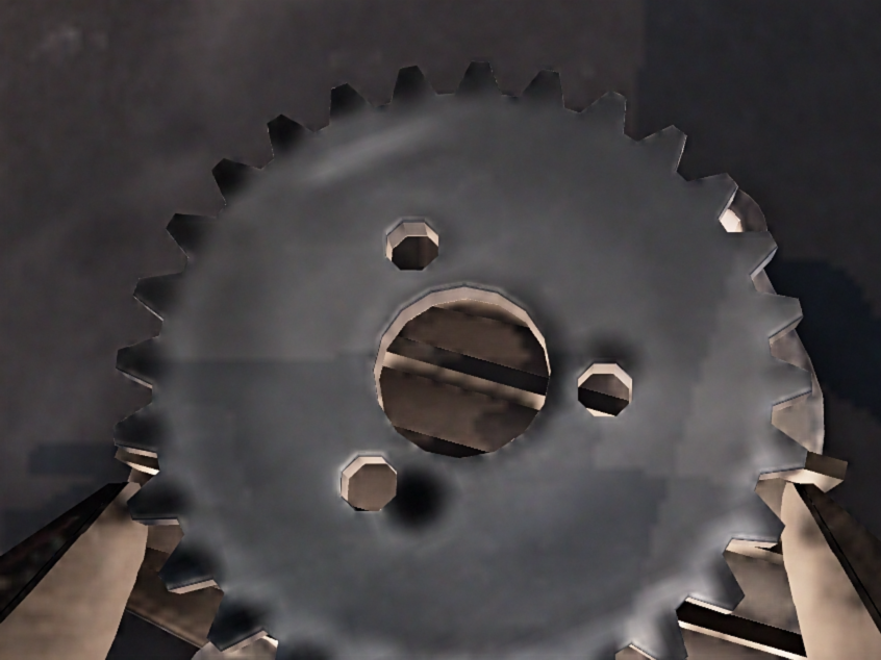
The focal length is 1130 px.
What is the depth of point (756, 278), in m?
0.144
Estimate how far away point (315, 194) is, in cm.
10.7
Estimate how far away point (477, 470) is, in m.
0.099
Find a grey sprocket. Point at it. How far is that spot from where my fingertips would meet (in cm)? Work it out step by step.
Where the fingertips would meet: at (464, 494), depth: about 10.6 cm
Grey sprocket: at (283, 246), depth: about 10.6 cm
Ahead = object depth - fingertip depth = 10.6 - 10.6 = 0.0 cm
Right of the fingertips: about -1.7 cm
Down from the fingertips: about -2.3 cm
Straight-line distance = sqrt(ahead^2 + right^2 + down^2) = sqrt(0.0^2 + (-1.7)^2 + (-2.3)^2) = 2.9 cm
